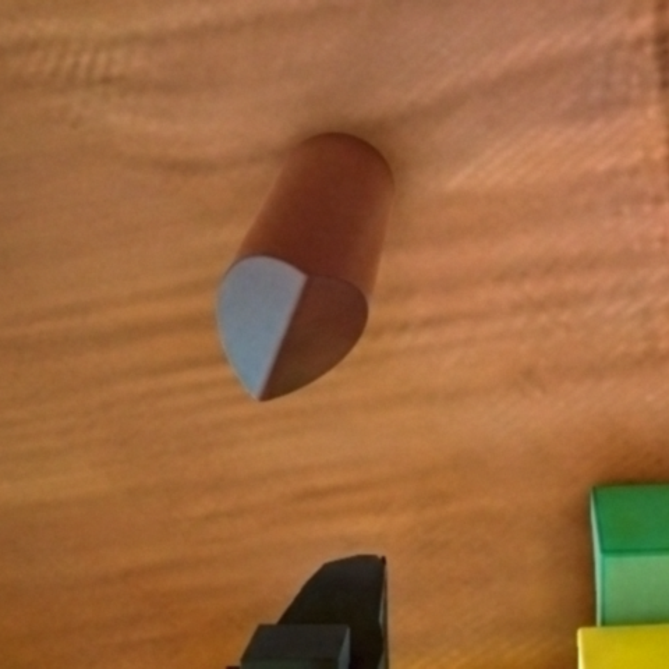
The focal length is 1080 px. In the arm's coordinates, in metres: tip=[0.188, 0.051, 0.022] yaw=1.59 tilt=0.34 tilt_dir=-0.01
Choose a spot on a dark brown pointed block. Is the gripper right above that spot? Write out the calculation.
Dark brown pointed block: at (339, 225)
Going straight down, the gripper lands at: (518, 372)
Offset right in the image ~ -0.036 m
Offset up in the image ~ 0.062 m
Image right, in the arm's axes = (cos(yaw), sin(yaw)) = (cos(1.59), sin(1.59)) = (-0.019, 1.000)
Image up, in the arm's axes = (-sin(yaw), cos(yaw)) = (-1.000, -0.019)
Move = offset right * image right + offset up * image up = -0.036 * (-0.019, 1.000) + 0.062 * (-1.000, -0.019) = (-0.061, -0.037) m
Goal = tip + move = (0.188, 0.051) + (-0.061, -0.037) = (0.127, 0.014) m
Length of the move = sqrt((-0.061)**2 + (-0.037)**2) = 0.071 m
Lined up (within 0.02 m)? 0.071 >= 0.02, so no
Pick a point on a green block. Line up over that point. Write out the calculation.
Green block: at (662, 526)
Going straight down, the gripper lands at: (518, 372)
Offset right in the image ~ 0.036 m
Offset up in the image ~ -0.033 m
Image right, in the arm's axes = (cos(yaw), sin(yaw)) = (cos(1.59), sin(1.59)) = (-0.019, 1.000)
Image up, in the arm's axes = (-sin(yaw), cos(yaw)) = (-1.000, -0.019)
Move = offset right * image right + offset up * image up = 0.036 * (-0.019, 1.000) + (-0.033) * (-1.000, -0.019) = (0.032, 0.037) m
Goal = tip + move = (0.188, 0.051) + (0.032, 0.037) = (0.220, 0.088) m
Length of the move = sqrt(0.032**2 + 0.037**2) = 0.049 m
Lined up already (within 0.02 m)? 0.049 >= 0.02, so no
